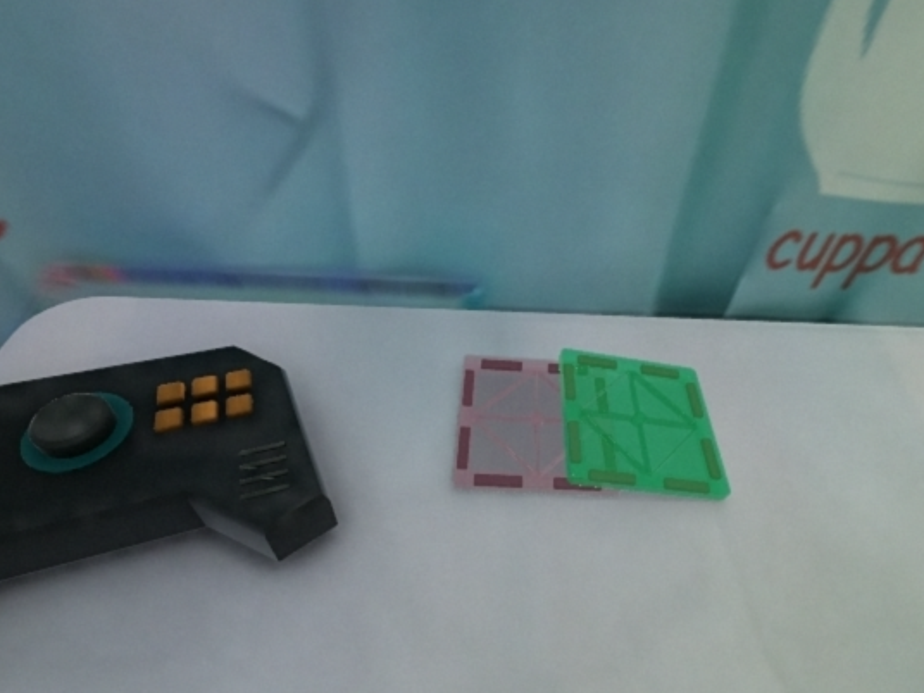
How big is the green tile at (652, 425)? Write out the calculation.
True span ~ 7.6 cm
Endpoints: (561, 415), (713, 432)
Span in the image = sqrt((713 - 561)**2 + (432 - 415)**2) = 153 px
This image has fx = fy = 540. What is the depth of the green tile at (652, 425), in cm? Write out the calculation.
Depth = focal length * true span / span in the image = 540 * 7.6 / 153 = 26.8 cm
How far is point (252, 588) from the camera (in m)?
0.197
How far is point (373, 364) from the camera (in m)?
0.274
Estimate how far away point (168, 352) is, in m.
0.265
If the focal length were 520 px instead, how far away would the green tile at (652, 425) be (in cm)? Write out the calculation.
Depth = focal length * true span / span in the image = 520 * 7.6 / 153 = 25.8 cm
